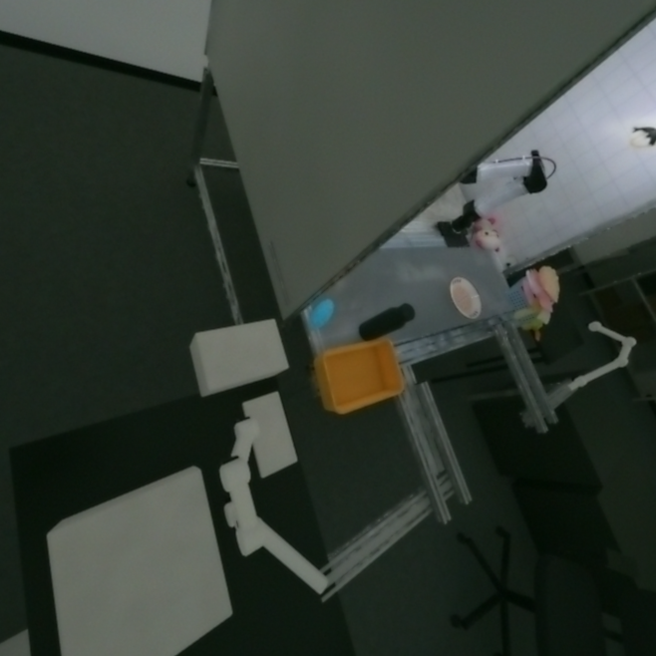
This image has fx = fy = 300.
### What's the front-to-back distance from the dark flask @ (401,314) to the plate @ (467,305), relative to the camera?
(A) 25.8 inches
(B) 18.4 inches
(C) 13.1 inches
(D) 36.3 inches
B

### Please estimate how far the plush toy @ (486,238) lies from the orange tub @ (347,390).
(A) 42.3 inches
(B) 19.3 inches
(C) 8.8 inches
A

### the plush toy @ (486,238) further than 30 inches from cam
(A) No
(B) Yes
B

